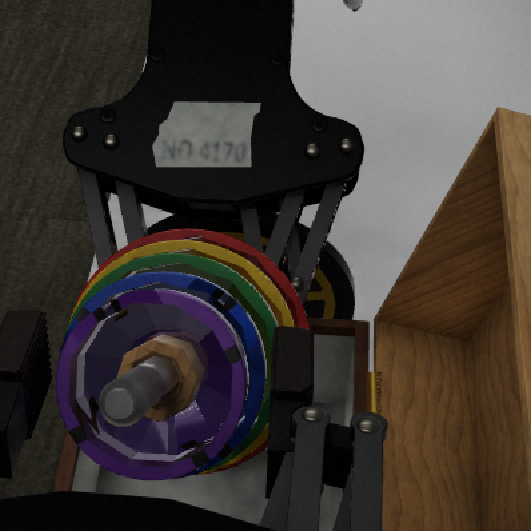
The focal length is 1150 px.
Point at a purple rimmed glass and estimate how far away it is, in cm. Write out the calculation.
Position in the image: (179, 443)
Opposite edges: (56, 384), (247, 384)
Span in the image = 247 - 56 = 191 px
True span ≈ 3.8 cm
Distance from the camera = focal length * true span / span in the image = 1150 * 3.8 / 191 = 22.9 cm
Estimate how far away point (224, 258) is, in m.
0.28
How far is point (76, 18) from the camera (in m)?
2.04
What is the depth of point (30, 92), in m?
1.91
